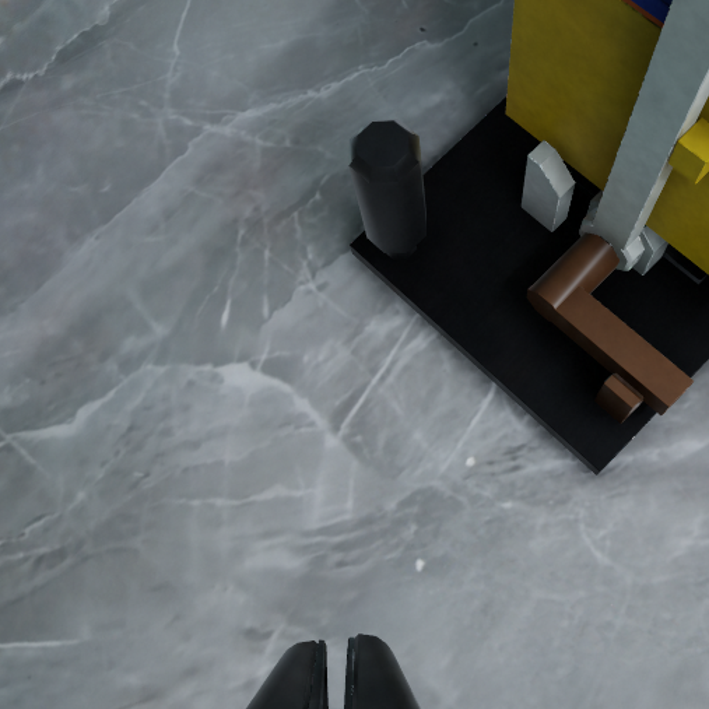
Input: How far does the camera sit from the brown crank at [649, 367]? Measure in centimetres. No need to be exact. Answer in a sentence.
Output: Along the camera's viewing axis, the brown crank at [649, 367] is 27 cm out.
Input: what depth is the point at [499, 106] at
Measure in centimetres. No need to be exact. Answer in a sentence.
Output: The z-distance from the camera to the point at [499, 106] is 33 cm.
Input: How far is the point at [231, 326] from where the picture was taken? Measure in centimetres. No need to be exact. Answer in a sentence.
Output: The point at [231, 326] appears at a camera distance of 33 cm.
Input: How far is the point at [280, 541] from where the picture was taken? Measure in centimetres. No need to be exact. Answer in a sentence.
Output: Looking through the camera, the point at [280, 541] is about 30 cm away.
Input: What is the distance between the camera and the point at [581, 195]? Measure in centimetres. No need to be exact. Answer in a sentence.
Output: From the look of it, the point at [581, 195] is 32 cm from the camera.
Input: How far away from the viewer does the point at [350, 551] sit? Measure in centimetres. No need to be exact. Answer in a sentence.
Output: From the look of it, the point at [350, 551] is 30 cm from the camera.
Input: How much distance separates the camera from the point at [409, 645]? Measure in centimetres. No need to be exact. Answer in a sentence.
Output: The distance from the camera to the point at [409, 645] comes out to 29 cm.
